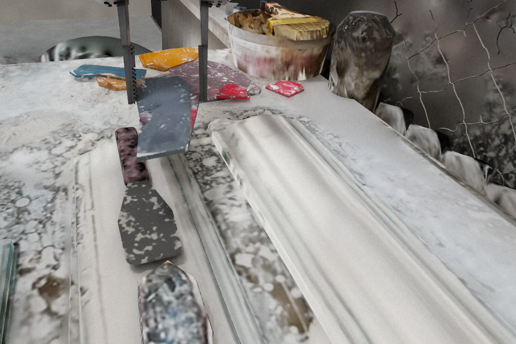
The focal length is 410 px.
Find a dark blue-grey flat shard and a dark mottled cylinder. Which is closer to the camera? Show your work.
Dark blue-grey flat shard: pixel (160, 119), depth ~ 36.3 cm
Dark mottled cylinder: pixel (347, 75), depth ~ 63.3 cm
Depths: 36.3 < 63.3
Answer: dark blue-grey flat shard
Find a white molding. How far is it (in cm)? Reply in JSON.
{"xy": [336, 255], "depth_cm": 33.0}
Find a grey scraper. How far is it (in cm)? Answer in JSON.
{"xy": [149, 224], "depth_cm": 33.7}
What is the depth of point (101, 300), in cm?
29.7
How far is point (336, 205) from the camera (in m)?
0.379
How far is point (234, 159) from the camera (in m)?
0.466
